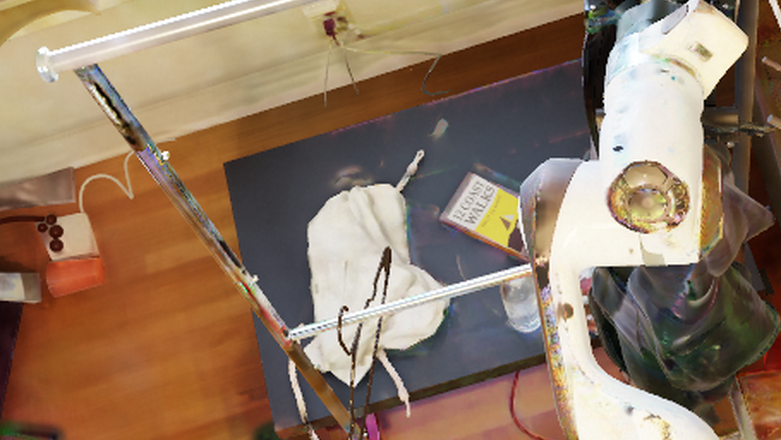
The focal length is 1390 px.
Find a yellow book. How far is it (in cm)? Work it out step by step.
Pixel: (490, 224)
Edges: (482, 242), (506, 188)
Size in the image = √((506 − 482)² + (242 − 188)²) = 59 px
Actual size ≈ 11.1 cm
Distance from the camera = focal length × actual size / size in the image = 1390 × 11.1 / 59 = 261.5 cm
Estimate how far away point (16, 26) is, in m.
2.58
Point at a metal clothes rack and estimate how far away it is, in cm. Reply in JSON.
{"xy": [194, 26], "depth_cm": 134.7}
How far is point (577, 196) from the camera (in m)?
1.22
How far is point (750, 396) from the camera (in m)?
2.77
